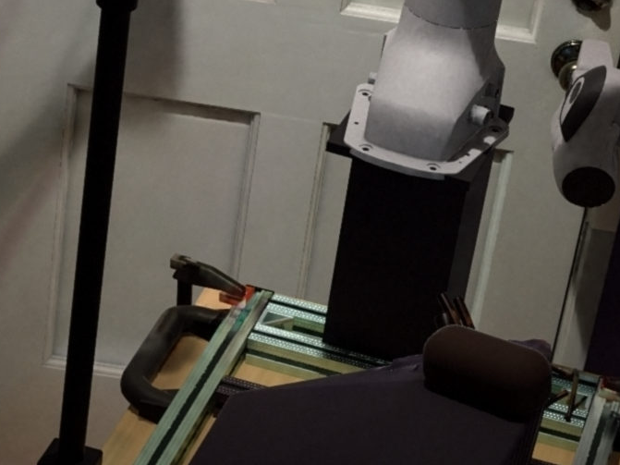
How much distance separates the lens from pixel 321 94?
11.025 feet

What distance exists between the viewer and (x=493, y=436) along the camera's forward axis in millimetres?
2395

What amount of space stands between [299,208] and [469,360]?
1065 millimetres

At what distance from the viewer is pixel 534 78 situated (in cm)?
332.4

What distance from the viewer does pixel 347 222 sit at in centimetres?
272.7

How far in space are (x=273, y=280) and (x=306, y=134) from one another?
0.260 m

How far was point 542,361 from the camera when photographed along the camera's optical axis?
241.5 centimetres

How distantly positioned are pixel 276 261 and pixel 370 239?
0.793 meters

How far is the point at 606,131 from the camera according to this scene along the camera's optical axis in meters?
2.978

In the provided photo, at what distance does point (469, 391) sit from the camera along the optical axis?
243.4cm

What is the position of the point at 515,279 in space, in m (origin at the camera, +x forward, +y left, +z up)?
(3.500, -0.312, -0.072)

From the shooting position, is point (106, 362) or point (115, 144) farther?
point (106, 362)

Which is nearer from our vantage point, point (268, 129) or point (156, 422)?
point (156, 422)

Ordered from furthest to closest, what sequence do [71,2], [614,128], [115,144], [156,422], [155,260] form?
[155,260], [71,2], [614,128], [156,422], [115,144]

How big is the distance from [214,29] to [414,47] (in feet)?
2.508

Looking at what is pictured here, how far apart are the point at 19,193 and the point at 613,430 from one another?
1131mm

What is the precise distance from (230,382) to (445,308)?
27.5 cm

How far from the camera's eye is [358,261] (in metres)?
2.747

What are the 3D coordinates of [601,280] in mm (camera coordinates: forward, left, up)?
(3467, -440, -72)

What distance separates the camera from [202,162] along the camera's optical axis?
3451 mm

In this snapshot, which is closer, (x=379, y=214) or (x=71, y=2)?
(x=379, y=214)

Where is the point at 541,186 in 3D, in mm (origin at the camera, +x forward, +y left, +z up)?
(3414, -344, 68)

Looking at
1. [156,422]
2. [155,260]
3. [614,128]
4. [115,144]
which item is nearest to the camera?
[115,144]
